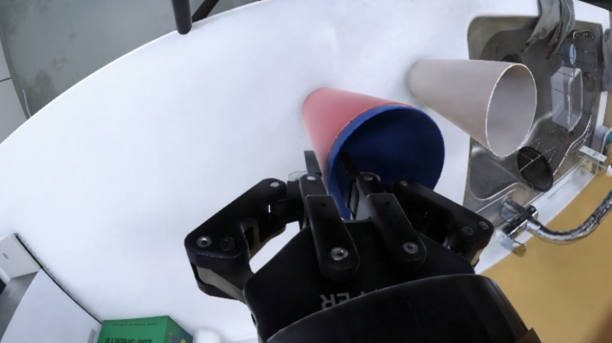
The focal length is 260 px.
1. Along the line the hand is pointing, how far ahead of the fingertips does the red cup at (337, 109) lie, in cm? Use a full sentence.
Depth-wise, along the approach, the red cup at (337, 109) lies in front of the fingers by 2.6 centimeters.
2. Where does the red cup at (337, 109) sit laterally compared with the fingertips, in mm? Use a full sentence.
Measured left/right from the fingertips, the red cup at (337, 109) sits 12 millimeters to the right.
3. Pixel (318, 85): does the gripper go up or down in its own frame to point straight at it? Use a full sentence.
For pointing at pixel (318, 85), the required vertical shift in gripper coordinates is up.
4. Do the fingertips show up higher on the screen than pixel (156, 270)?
Yes.
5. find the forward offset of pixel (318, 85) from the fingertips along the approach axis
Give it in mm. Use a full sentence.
The gripper's remaining advance to be level with pixel (318, 85) is 147 millimeters.
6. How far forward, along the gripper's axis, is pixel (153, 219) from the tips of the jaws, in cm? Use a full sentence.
In the gripper's forward direction, the gap from the tips to pixel (153, 219) measures 12.2 centimeters.
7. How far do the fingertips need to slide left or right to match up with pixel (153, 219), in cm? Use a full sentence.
The lateral shift required before the jaws line up with pixel (153, 219) is 21.6 centimeters to the left.
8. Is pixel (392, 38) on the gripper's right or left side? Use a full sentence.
Horizontally, pixel (392, 38) is offset from the gripper to the right.
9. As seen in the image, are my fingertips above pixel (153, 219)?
Yes.
